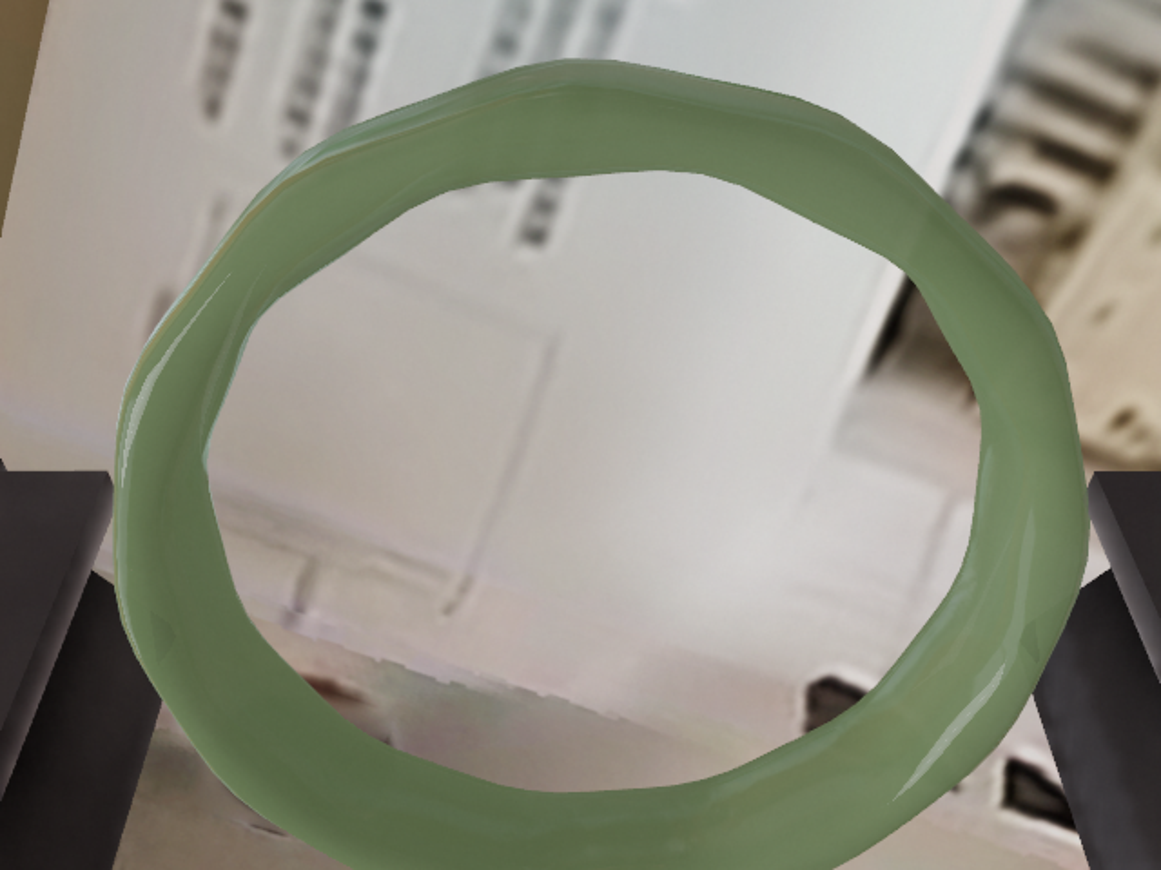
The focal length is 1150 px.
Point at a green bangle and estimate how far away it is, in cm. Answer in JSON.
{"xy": [378, 787], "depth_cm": 9.6}
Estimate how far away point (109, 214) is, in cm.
10.4
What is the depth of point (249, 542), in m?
0.112
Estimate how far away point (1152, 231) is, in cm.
10.2
